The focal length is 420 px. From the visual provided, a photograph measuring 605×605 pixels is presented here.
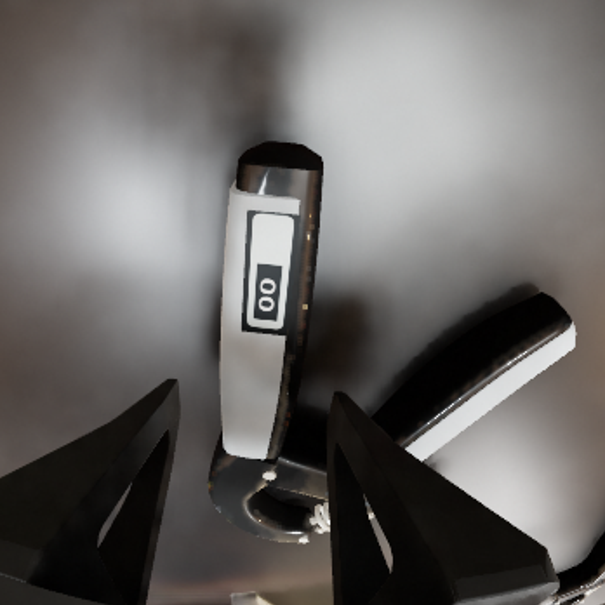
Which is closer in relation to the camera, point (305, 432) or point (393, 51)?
point (393, 51)

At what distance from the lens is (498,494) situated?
0.561ft

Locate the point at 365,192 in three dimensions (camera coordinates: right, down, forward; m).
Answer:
(0.018, -0.030, 0.111)

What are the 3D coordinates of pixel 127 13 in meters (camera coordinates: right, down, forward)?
(-0.045, -0.080, 0.087)

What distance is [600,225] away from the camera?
0.366 ft

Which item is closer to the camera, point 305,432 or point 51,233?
point 51,233

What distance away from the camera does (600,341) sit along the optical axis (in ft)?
0.43

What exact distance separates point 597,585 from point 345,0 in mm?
362

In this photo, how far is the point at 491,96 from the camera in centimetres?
9.7

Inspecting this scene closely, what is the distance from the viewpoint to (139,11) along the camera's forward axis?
87 mm

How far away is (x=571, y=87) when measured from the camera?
0.09 metres

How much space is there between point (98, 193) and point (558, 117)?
0.454 feet

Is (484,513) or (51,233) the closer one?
(484,513)

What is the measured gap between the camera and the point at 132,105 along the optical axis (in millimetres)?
100

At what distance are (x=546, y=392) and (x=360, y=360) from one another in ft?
0.26

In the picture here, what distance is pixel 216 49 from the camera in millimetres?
93

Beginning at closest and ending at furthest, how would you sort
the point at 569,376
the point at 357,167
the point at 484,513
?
1. the point at 484,513
2. the point at 357,167
3. the point at 569,376

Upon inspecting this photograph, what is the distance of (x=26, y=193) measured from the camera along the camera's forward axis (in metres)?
0.11

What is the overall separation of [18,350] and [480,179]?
0.576 ft

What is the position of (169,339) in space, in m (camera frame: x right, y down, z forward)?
(-0.045, 0.012, 0.134)

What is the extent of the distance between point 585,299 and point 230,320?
0.12 meters

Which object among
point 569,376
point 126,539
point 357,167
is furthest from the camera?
point 569,376

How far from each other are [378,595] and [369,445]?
30mm
